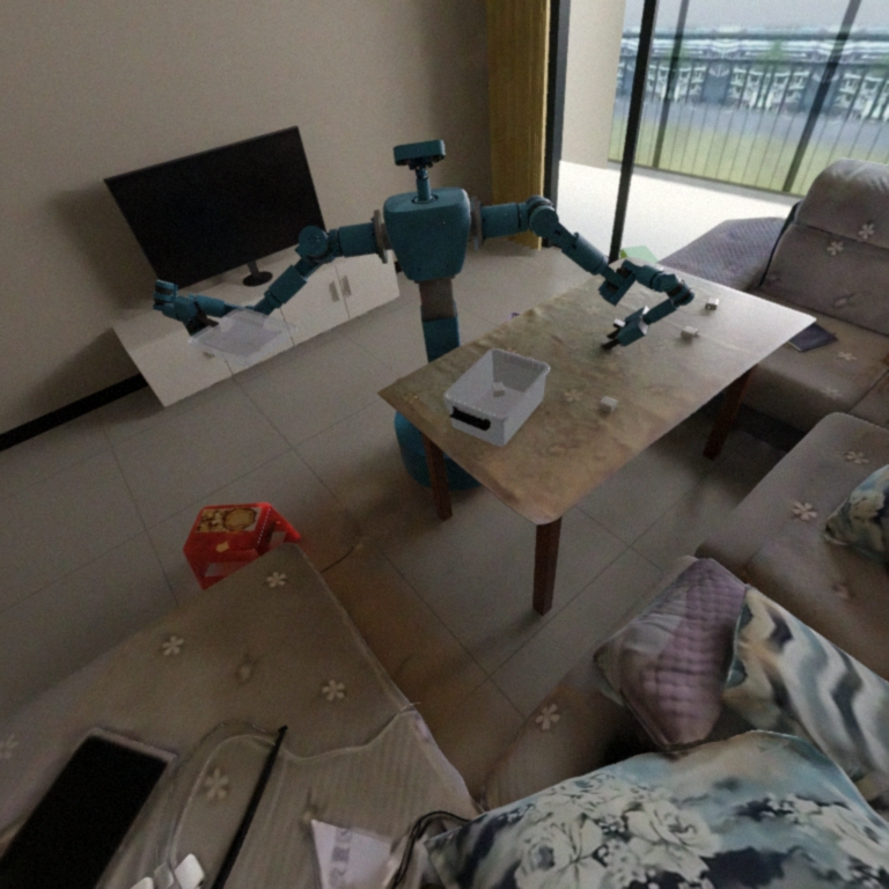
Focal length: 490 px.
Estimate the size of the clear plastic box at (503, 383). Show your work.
True size ≈ 31.5 cm
Edge pixels: (464, 431), (526, 357)
Size in pixels = √((526 − 464)² + (431 − 357)²) = 97 px
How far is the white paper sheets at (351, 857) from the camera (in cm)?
110.7
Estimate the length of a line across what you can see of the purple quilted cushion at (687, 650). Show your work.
True size ≈ 28.2 cm
Edge pixels: (647, 605), (722, 688)
Size in pixels = √((722 − 647)² + (688 − 605)²) = 112 px
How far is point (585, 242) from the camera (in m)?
1.663
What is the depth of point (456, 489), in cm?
226.4
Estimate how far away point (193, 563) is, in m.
1.952
